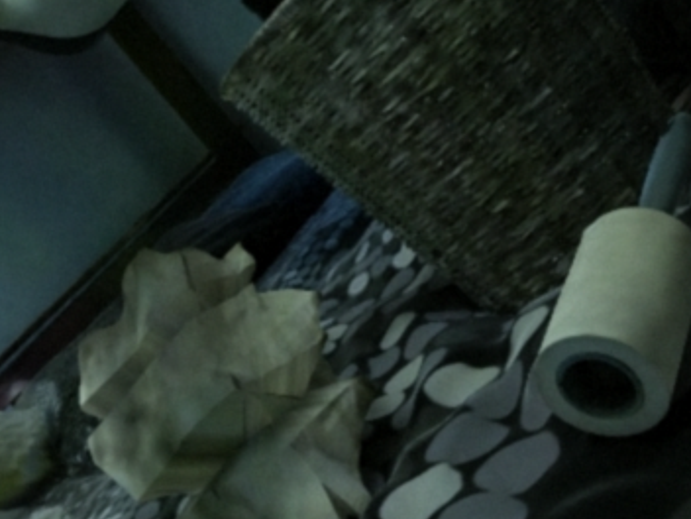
Which is more close to camera, the surface at (401, 146) or the lint roller @ (635, 282)? Return JSON.

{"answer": "lint roller @ (635, 282)"}

Let me check the distance from the white cloth @ (262, 459) to the surface at (425, 498). Answer in inches. Return JSON.

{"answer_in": 4.8}

Check whether the distance from the camera to the white cloth @ (262, 459) exceeds 50 inches. Return JSON.

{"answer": false}

Depth reading at the surface at (75, 508)? Answer in inches. Return JSON.

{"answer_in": 47.7}

How far off is the surface at (548, 374) from whoever took this picture? Answer in inches. Return JSON.

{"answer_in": 20.2}

Of the two, the surface at (26, 126) and the surface at (446, 215), which one is farther back? Return JSON.

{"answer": "surface at (26, 126)"}

